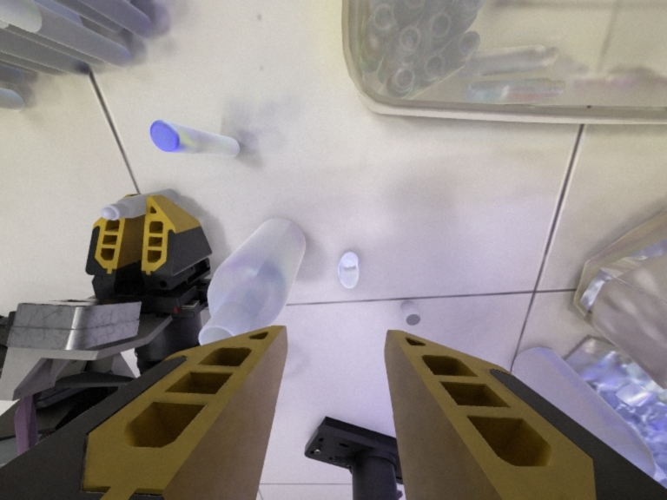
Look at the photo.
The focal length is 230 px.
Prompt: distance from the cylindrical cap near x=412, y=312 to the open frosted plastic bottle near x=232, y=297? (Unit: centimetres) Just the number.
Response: 18.3

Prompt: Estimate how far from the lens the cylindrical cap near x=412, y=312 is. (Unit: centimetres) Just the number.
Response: 24.3

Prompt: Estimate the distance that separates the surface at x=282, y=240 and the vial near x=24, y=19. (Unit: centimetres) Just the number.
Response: 18.3

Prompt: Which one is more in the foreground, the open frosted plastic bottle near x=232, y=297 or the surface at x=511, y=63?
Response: open frosted plastic bottle near x=232, y=297

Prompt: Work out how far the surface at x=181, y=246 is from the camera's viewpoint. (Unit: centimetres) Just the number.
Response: 19.4

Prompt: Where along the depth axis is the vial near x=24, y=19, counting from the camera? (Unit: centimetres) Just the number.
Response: 12.5

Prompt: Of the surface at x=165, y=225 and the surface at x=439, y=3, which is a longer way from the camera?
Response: surface at x=165, y=225

